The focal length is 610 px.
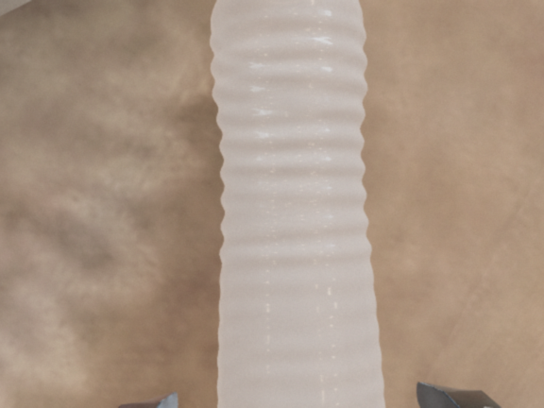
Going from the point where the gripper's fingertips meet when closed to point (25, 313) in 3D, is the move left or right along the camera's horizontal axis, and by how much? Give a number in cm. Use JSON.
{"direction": "left", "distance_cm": 11.0}

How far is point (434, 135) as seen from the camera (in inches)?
9.92

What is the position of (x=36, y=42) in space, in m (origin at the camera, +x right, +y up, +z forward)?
(-0.097, 0.066, 0.250)

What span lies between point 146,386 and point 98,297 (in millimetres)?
41

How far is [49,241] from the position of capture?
0.250 m

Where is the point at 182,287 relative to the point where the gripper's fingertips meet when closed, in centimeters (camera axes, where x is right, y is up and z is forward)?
(-4.6, 3.6, 2.1)

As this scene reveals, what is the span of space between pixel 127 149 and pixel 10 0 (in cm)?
8.8

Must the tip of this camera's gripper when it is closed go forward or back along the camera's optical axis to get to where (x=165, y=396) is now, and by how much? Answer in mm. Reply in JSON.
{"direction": "back", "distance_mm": 22}

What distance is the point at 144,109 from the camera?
25.0 centimetres

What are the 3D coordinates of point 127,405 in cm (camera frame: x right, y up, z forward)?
(-4.4, -6.2, 18.6)

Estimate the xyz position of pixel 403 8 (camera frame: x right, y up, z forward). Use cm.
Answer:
(5.5, 8.1, 25.2)

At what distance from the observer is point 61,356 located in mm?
250

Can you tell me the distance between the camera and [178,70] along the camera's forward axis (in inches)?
9.87

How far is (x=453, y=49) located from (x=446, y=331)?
0.117 m

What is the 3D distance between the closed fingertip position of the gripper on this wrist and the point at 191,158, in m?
0.101

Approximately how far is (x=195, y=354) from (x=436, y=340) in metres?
0.100

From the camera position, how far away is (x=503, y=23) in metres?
0.253

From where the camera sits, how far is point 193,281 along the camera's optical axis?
0.821ft

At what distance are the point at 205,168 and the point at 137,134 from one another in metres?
0.031

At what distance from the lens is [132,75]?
25.0 cm

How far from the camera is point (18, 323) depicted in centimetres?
24.9

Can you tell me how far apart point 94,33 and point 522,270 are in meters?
0.202
